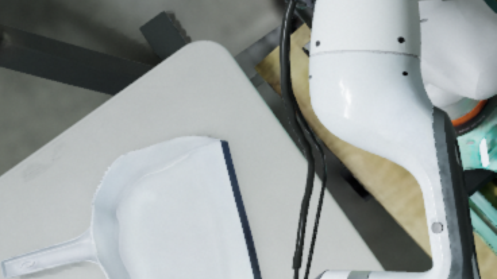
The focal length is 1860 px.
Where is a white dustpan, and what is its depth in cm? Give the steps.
Pixel: (161, 201)
Opposite edges: (1, 272), (245, 211)
Apparent size = sqrt((245 - 1)**2 + (272 - 211)**2) = 252 px
Real size ~ 34.2 cm
Depth = focal length * real size / apparent size = 1860 * 34.2 / 252 = 252.4 cm
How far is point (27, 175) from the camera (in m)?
2.652
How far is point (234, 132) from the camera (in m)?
2.563
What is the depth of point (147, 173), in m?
2.584
